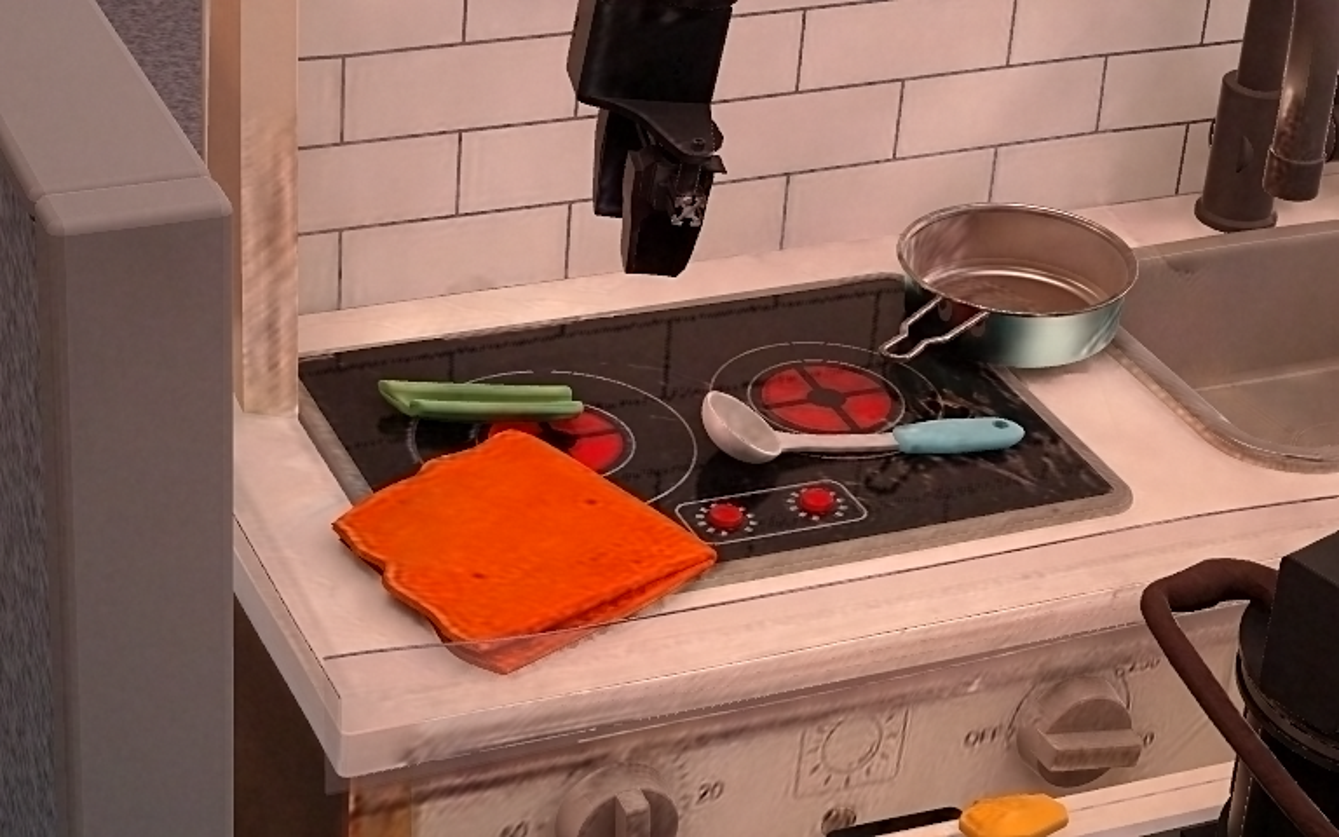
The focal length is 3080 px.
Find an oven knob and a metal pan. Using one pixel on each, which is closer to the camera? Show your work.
Oven knob: pixel (1085, 707), depth ≈ 112.1 cm
Metal pan: pixel (1015, 295), depth ≈ 128.5 cm
Compare the depths: 112.1 < 128.5
Closer: oven knob
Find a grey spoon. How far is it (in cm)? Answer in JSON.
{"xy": [722, 422], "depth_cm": 113.8}
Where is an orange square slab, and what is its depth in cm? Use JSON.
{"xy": [557, 523], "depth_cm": 109.6}
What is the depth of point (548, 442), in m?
1.159
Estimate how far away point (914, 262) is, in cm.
127.7
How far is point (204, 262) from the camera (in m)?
0.723
